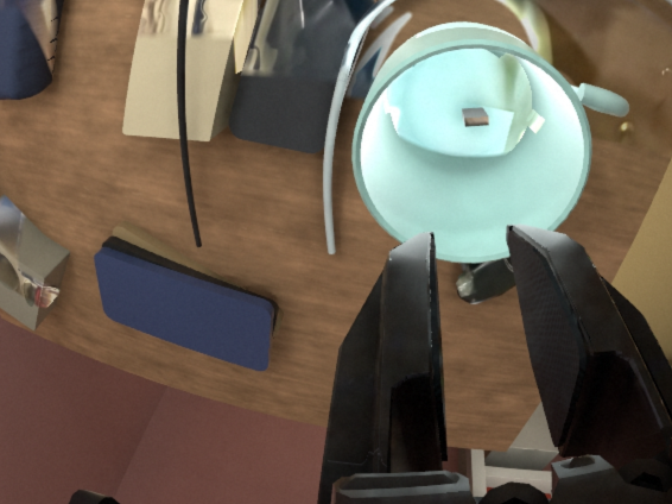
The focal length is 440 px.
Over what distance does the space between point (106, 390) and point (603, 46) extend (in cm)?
104.8

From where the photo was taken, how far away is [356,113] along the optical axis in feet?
0.75

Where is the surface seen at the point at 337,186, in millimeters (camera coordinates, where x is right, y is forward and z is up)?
(1, 257, 38)

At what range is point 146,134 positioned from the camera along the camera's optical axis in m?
0.23

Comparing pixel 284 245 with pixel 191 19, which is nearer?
pixel 191 19

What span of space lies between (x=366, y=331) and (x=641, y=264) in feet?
4.20

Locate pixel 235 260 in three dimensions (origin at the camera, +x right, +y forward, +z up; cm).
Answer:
(-7.0, 30.4, -0.7)

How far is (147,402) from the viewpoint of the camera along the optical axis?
113.0 centimetres

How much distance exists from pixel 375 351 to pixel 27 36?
0.27m

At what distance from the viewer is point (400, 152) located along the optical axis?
21.3cm

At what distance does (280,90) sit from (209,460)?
115.0 cm

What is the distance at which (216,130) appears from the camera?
231 millimetres

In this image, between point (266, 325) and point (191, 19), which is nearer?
point (191, 19)

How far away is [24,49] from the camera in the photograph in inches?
8.03

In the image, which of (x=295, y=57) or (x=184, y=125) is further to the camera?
(x=295, y=57)

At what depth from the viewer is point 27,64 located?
0.21 m

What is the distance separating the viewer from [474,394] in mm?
339
